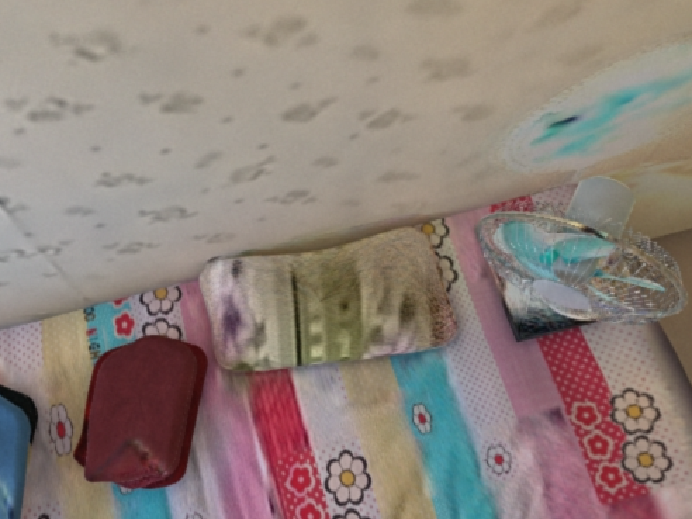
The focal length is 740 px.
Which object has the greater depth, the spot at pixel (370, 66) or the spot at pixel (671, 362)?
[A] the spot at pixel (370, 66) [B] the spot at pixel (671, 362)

[B] the spot at pixel (671, 362)

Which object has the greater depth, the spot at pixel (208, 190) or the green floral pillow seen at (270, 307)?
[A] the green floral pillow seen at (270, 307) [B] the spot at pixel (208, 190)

[A] the green floral pillow seen at (270, 307)

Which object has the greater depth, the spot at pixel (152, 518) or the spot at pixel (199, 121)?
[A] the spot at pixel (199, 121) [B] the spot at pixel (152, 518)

[B] the spot at pixel (152, 518)

